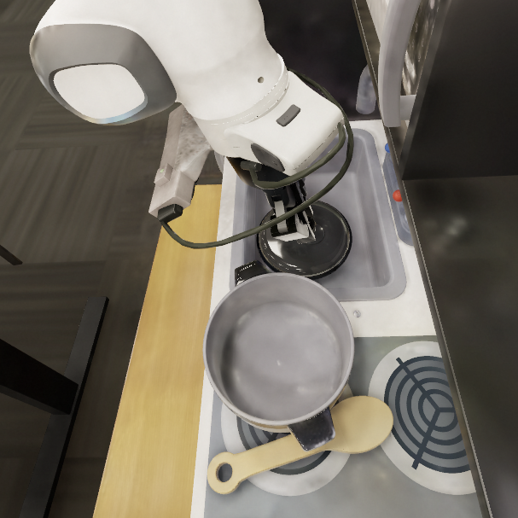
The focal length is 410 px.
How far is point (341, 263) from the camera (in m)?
0.498
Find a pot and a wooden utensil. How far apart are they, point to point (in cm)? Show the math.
Pot: at (275, 385), depth ≈ 36.8 cm
Wooden utensil: at (352, 437), depth ≈ 33.3 cm
Difference in the image plane ≈ 6.8 cm
Depth difference = 36.8 − 33.3 = 3.5 cm
Distance = √(difference in the image plane² + depth difference²) = √(6.8² + 3.5²) = 7.6 cm
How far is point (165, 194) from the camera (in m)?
0.353
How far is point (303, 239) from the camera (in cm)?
49.0
